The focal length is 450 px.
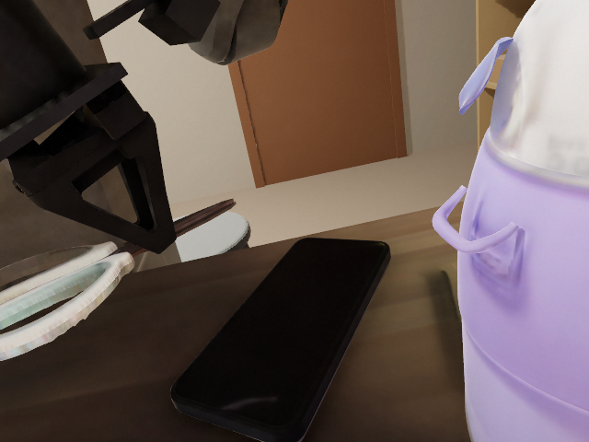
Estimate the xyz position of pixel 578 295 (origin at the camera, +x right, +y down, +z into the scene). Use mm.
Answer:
(55, 14, 87)

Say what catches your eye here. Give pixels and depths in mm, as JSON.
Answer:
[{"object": "black phone", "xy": [295, 319], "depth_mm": 247}]

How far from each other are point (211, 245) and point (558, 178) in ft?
3.26

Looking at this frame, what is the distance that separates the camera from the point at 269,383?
20.7 cm

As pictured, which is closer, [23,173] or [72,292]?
[23,173]

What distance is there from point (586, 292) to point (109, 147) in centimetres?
19.7

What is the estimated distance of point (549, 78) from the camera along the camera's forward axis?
3.55 inches

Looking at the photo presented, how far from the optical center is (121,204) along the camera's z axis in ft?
1.39

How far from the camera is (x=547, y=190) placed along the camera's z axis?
0.297ft

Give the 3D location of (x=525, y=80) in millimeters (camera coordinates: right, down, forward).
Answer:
(50, -30, 97)

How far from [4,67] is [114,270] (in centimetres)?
10.5

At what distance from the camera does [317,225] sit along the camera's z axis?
2132 mm

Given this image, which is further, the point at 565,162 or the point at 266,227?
the point at 266,227

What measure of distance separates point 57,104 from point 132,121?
35mm

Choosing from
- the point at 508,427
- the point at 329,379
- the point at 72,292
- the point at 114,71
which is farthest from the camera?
the point at 72,292

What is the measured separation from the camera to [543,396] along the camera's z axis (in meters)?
0.10

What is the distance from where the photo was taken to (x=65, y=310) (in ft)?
0.67

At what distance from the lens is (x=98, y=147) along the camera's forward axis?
209 millimetres
